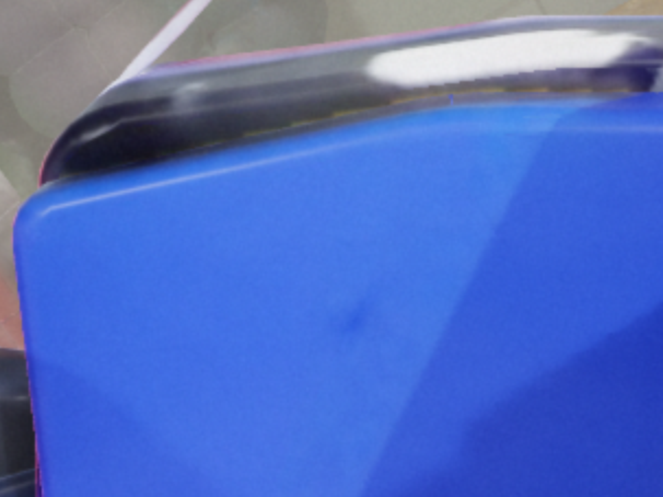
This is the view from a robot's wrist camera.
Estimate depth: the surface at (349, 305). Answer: ~14.1 cm
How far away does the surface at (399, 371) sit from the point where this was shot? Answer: ~14.4 cm
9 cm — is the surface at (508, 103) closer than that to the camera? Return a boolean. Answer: False
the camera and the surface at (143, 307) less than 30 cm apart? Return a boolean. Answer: True
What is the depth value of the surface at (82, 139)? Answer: ~14.2 cm
